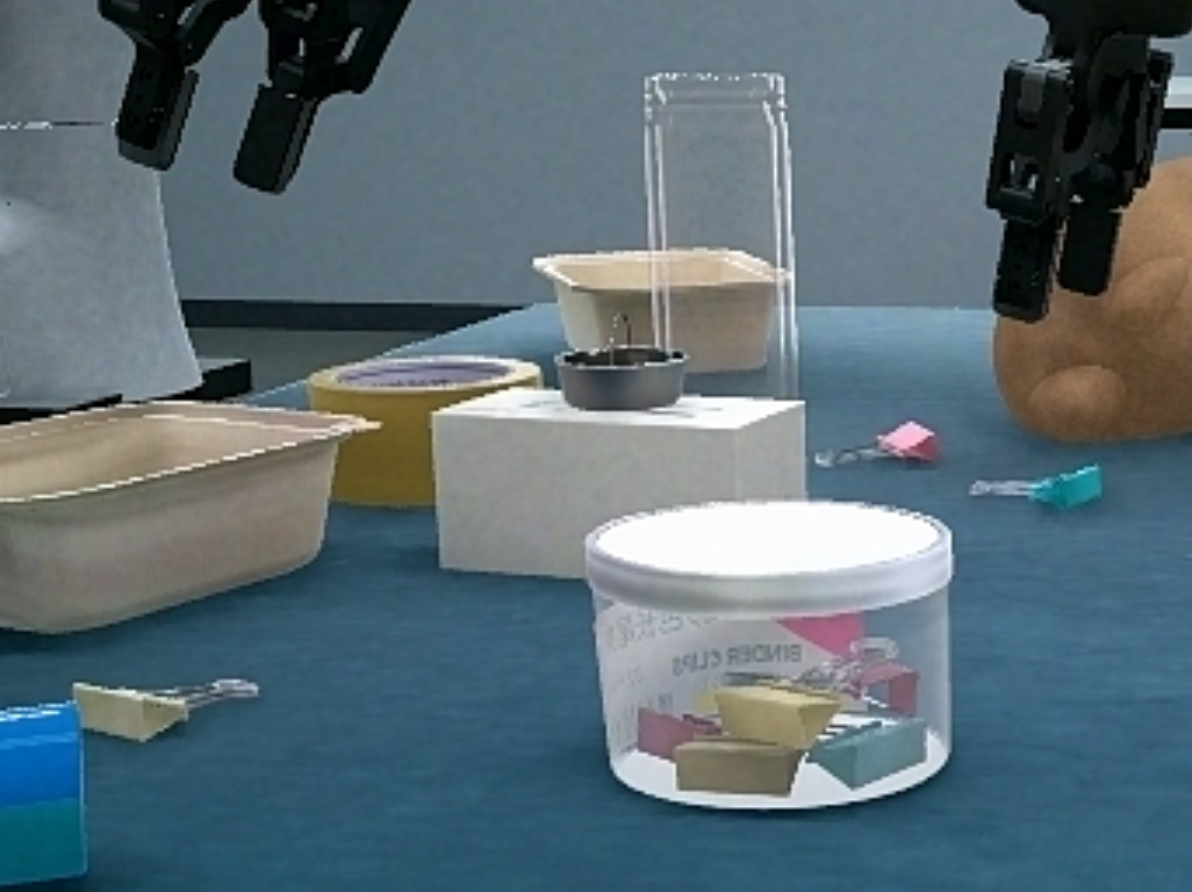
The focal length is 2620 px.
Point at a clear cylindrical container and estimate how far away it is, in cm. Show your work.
Position in the image: (730, 155)
Edges: (648, 240), (790, 234)
Apparent size = √((790 - 648)² + (240 - 234)²) = 142 px
Real size ≈ 6.4 cm
Distance from the camera = focal length · real size / apparent size = 2620 · 6.4 / 142 = 118.1 cm
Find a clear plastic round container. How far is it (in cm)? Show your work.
Position in the image: (890, 681)
Edges: (603, 702), (950, 695)
Apparent size = √((950 - 603)² + (702 - 695)²) = 347 px
Real size ≈ 9.5 cm
Distance from the camera = focal length · real size / apparent size = 2620 · 9.5 / 347 = 71.7 cm
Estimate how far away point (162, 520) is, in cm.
91.2
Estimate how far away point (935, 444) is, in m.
1.189
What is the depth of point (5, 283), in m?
1.288
